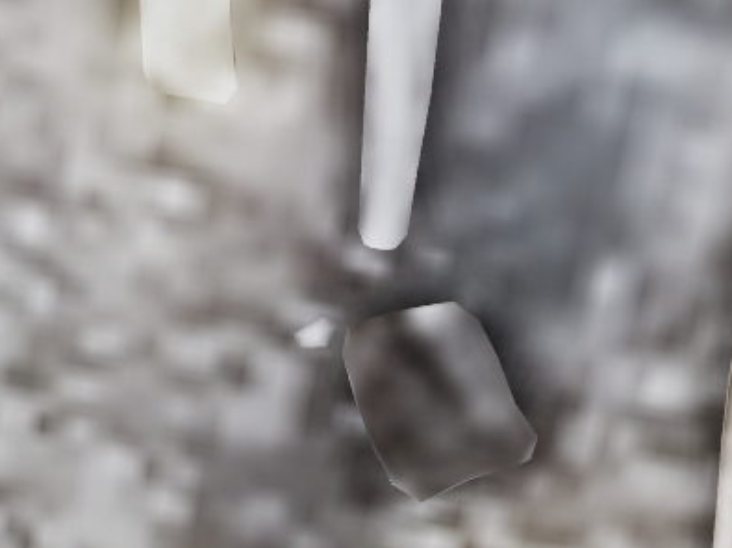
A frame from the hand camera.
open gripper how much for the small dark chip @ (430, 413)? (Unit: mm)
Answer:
14 millimeters
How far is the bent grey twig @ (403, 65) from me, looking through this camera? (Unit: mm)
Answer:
127 millimeters
